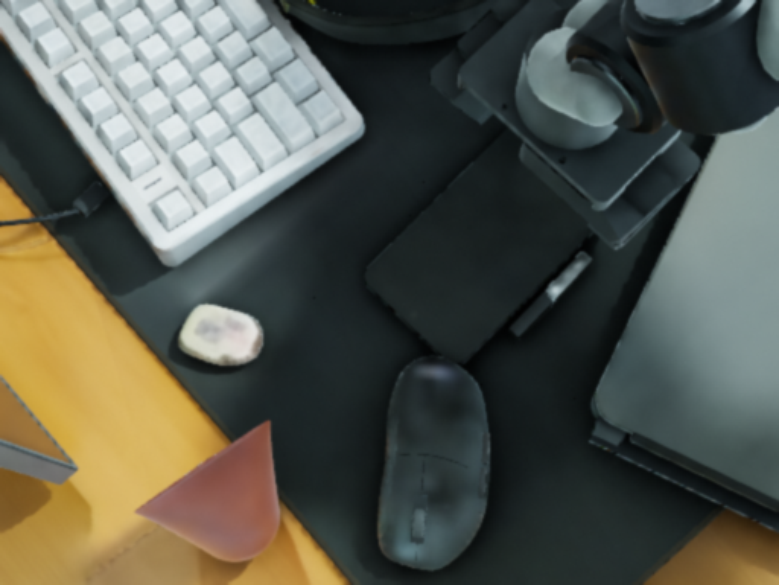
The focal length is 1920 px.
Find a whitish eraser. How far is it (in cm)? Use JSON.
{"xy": [218, 342], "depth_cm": 105.2}
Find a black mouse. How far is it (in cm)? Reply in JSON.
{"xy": [423, 500], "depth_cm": 100.5}
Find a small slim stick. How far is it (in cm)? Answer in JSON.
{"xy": [524, 322], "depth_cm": 105.4}
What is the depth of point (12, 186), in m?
1.090
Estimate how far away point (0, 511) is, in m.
1.050
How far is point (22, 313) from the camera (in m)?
1.076
